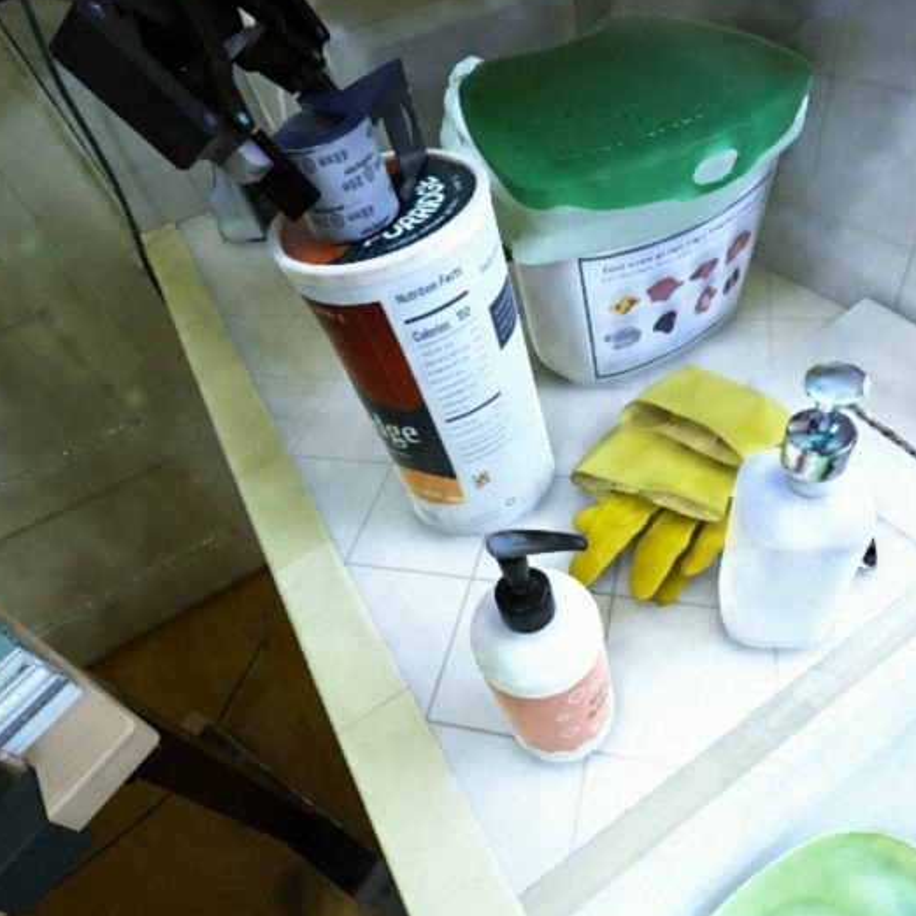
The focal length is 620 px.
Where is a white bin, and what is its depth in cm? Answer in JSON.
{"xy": [615, 271], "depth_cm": 48.4}
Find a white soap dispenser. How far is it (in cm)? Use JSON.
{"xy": [804, 585], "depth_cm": 33.4}
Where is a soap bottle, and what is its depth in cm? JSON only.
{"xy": [560, 701], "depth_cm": 30.4}
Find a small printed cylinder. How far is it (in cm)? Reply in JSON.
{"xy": [351, 202], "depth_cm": 31.7}
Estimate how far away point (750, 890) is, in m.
0.423
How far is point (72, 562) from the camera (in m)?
1.387
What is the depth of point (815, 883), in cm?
44.7
